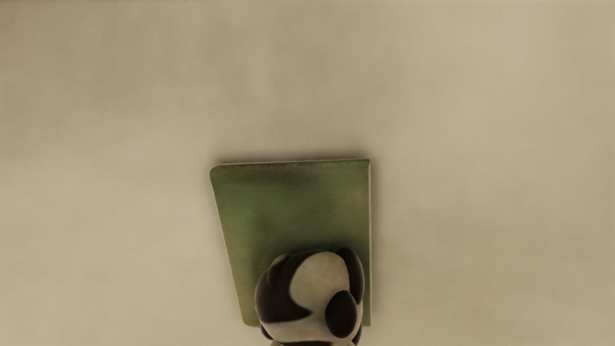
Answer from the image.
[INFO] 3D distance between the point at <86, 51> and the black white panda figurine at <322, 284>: 3.3 inches
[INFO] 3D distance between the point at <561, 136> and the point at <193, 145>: 3.9 inches
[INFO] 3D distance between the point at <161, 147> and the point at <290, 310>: 2.2 inches
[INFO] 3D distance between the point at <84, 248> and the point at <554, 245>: 5.9 inches
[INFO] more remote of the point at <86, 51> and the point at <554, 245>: the point at <554, 245>
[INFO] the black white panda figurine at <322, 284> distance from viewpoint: 4.8 inches
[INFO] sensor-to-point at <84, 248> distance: 5.8 inches
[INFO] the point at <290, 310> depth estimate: 4.9 inches
